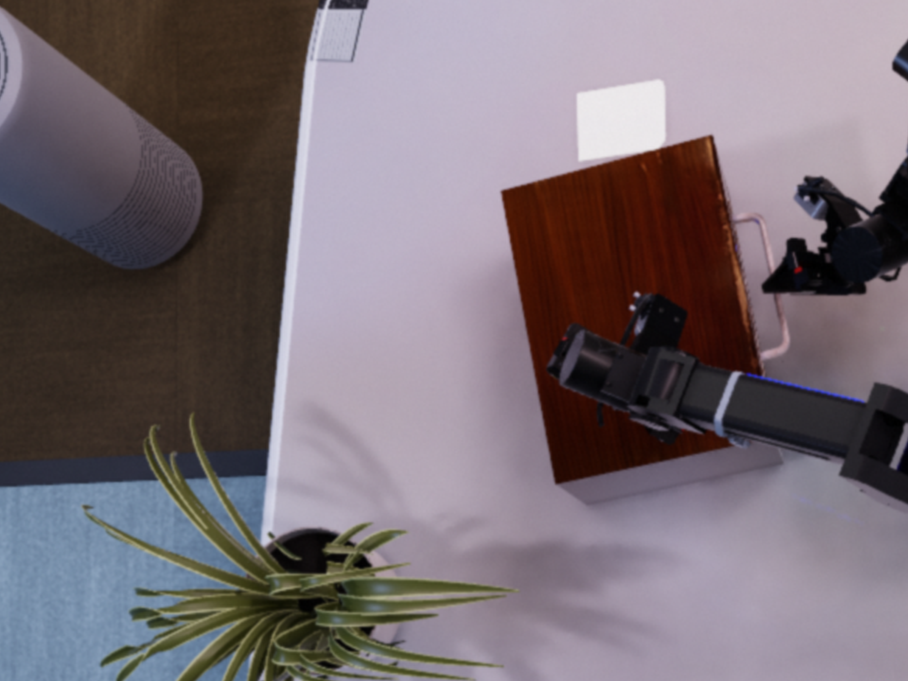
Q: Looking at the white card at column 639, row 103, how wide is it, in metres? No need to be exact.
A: 0.1 m
